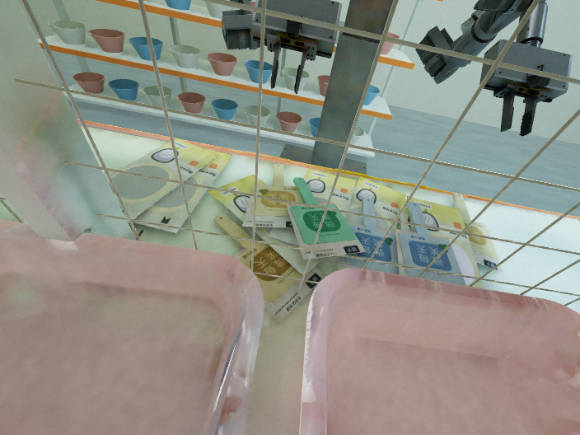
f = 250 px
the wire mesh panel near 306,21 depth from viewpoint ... 0.133 m
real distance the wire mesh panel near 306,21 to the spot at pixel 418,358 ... 0.347 m
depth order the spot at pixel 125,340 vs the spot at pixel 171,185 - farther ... The spot at pixel 171,185
